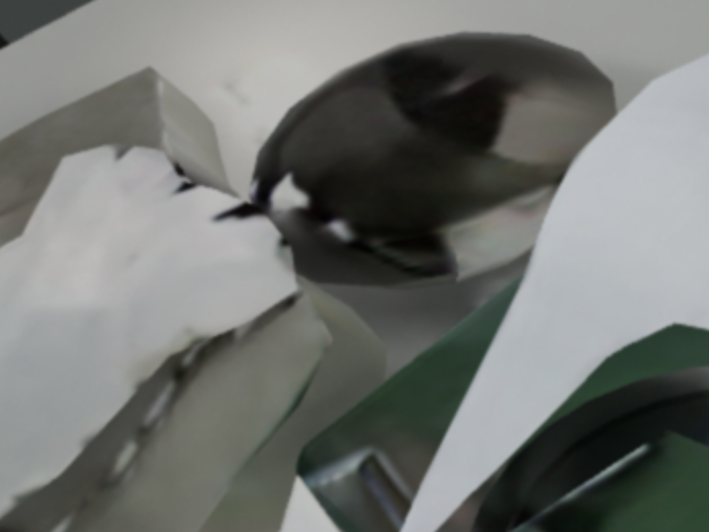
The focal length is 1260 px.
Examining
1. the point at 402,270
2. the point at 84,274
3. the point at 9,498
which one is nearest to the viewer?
the point at 9,498

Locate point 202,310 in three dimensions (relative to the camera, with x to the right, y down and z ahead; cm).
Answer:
(-3.5, 1.0, 29.5)

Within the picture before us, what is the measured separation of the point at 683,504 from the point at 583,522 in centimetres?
1.5

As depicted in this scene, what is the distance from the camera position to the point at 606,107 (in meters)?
0.34

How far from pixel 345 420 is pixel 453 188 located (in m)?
0.07

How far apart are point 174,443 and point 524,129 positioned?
120 millimetres

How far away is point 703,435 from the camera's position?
214mm

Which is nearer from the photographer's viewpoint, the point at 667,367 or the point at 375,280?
the point at 667,367

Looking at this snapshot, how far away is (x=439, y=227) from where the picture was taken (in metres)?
0.32

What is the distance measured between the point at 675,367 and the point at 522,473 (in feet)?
0.29

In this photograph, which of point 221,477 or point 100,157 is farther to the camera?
point 100,157

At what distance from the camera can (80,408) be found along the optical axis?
0.29 meters

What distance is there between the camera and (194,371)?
0.30 metres

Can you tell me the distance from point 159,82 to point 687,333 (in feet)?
0.60

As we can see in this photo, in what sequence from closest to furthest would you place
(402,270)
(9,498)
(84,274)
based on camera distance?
1. (9,498)
2. (84,274)
3. (402,270)

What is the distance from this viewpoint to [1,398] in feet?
0.94

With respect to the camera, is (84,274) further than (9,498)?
Yes

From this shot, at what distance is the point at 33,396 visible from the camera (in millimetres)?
287

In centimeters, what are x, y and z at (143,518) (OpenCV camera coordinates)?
(-4.8, 5.8, 29.4)

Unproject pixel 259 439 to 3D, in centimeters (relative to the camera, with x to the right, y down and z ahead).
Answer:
(-2.1, 3.9, 28.9)

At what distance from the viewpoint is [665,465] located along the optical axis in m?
0.19

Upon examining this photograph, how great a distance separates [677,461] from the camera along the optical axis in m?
0.19

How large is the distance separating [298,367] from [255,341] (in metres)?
0.01
